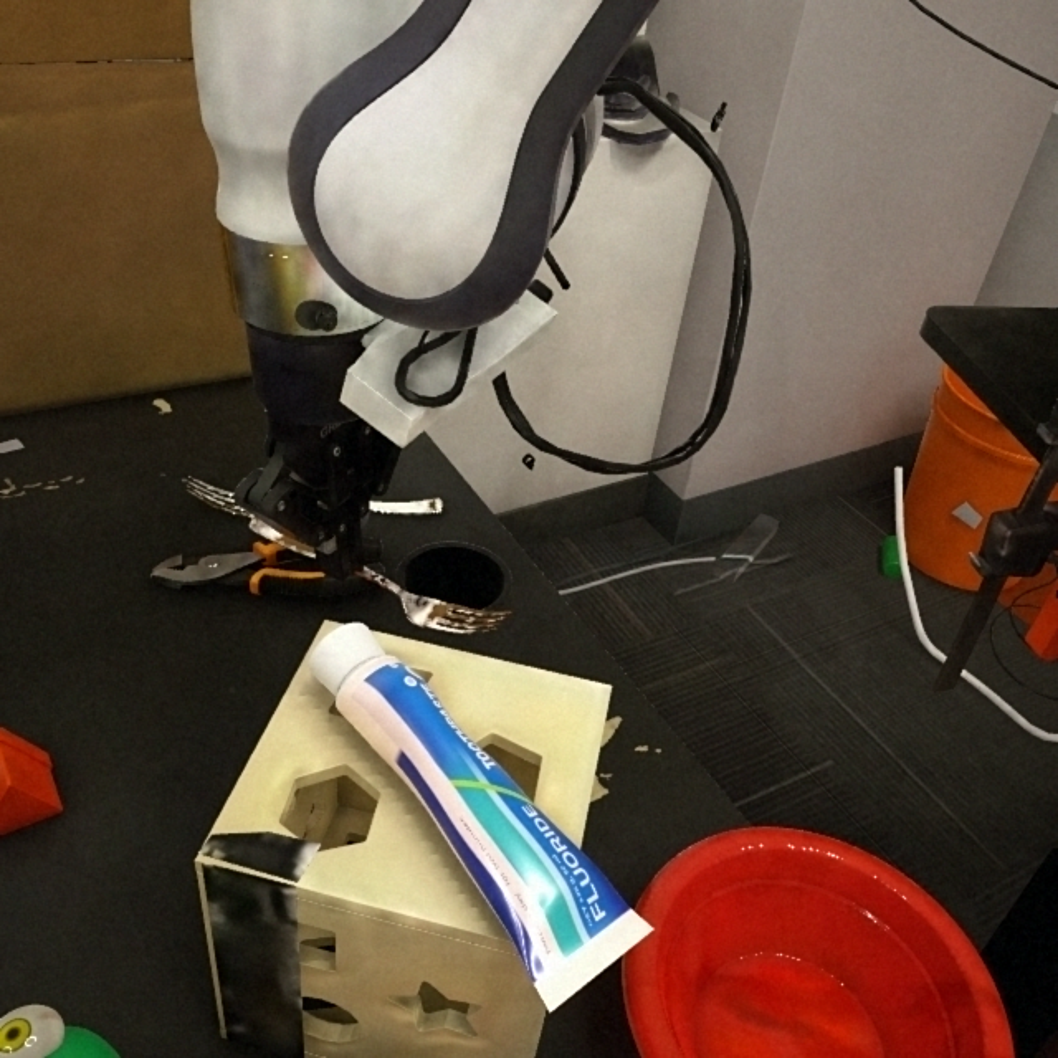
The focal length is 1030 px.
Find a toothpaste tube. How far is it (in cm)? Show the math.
Position in the image: (566, 926)
Edge pixels: (358, 666), (601, 970)
Apparent size = sqrt((601 - 358)^2 + (970 - 666)^2) = 389 px
Actual size ≈ 14.9 cm
Depth = focal length * actual size / apparent size = 1030 * 14.9 / 389 = 39.5 cm
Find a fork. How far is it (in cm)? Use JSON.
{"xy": [432, 615], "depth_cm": 61.7}
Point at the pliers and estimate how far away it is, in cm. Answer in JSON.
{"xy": [227, 574], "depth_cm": 69.7}
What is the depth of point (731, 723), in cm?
165.5
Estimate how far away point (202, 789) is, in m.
0.575
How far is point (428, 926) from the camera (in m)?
0.379
